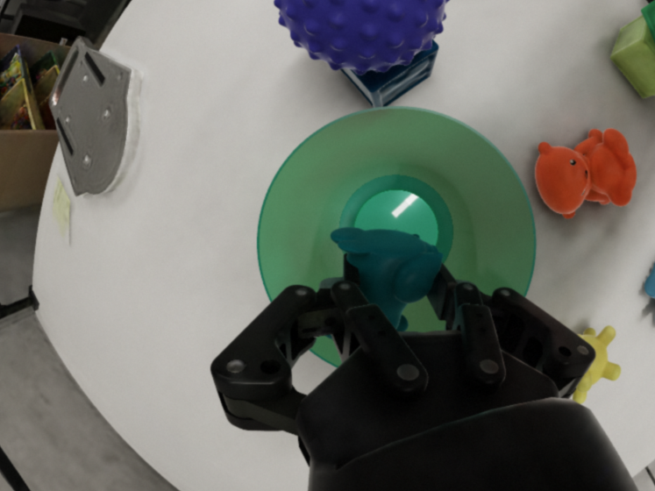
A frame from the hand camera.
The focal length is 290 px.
The depth of the point at [154, 30] exceeds that of the point at [557, 202] by 6.7 cm.
The depth of the point at [523, 16] is 14.8 cm.
In this image, the depth of the orange-red toy located at [597, 167] is roughly 13.7 cm.
The grey mounting plate located at [89, 135] is at a depth of 25.5 cm.
Measured from the camera, the point at [444, 345] is 8.8 cm away.
From the viewpoint of this photo, the point at [81, 180] is 27.3 cm away.
